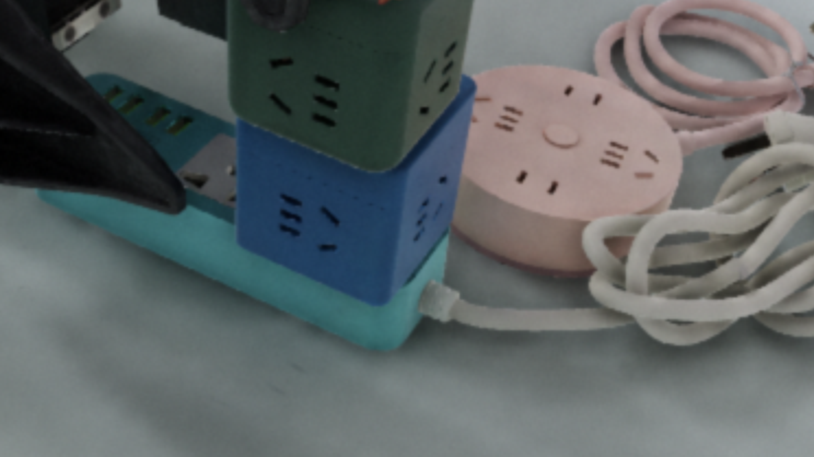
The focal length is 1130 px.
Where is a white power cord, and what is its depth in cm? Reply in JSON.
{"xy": [591, 318], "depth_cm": 40.6}
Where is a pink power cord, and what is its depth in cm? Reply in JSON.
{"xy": [727, 136], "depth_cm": 49.9}
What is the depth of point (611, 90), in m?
0.485
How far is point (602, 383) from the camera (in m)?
0.413
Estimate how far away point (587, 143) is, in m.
0.457
